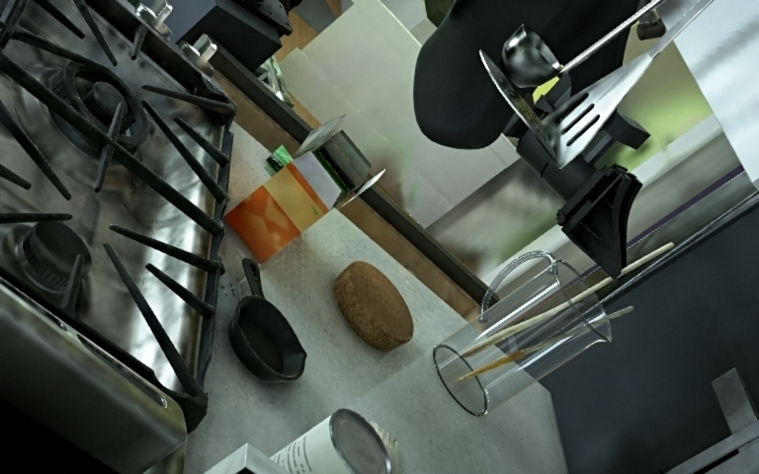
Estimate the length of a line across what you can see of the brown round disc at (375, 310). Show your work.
Actual size ~ 11.1 cm
Opposite edges: (346, 267), (399, 346)
Size in pixels = sqrt((399 - 346)**2 + (346 - 267)**2) = 95 px
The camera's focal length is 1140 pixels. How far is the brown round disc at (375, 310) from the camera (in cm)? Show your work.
Distance from the camera = focal length * actual size / size in pixels = 1140 * 11.1 / 95 = 133.2 cm
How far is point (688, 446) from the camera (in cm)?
145.0
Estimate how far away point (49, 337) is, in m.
0.788
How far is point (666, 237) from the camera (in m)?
1.752
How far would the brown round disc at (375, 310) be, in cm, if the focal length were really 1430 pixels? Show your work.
Distance from the camera = focal length * actual size / size in pixels = 1430 * 11.1 / 95 = 167.1 cm
